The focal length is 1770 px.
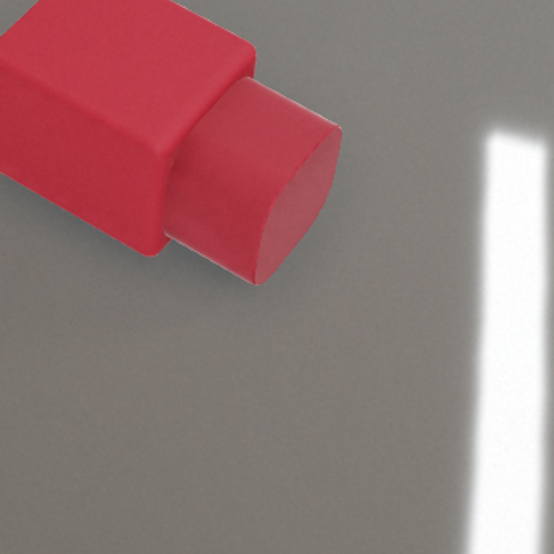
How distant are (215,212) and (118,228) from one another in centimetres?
2.5

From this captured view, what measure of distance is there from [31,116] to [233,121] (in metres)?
0.036

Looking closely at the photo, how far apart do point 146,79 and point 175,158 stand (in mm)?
15

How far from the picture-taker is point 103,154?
0.309m

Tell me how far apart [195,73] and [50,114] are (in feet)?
0.086

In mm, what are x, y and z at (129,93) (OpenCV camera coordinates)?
(-26, -32, 306)

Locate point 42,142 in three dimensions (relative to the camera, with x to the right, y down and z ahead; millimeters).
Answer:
(-42, -24, 317)

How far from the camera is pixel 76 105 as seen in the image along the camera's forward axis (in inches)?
11.96

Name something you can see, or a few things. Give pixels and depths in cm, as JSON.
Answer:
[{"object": "red block", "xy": [126, 68], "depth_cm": 30.9}]

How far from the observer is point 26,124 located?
31.6cm

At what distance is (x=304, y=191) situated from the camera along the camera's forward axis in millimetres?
314

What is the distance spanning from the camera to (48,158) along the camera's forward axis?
31.9 cm

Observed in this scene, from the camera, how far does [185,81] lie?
309 mm

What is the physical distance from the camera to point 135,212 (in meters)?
0.316

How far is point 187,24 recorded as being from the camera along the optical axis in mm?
317
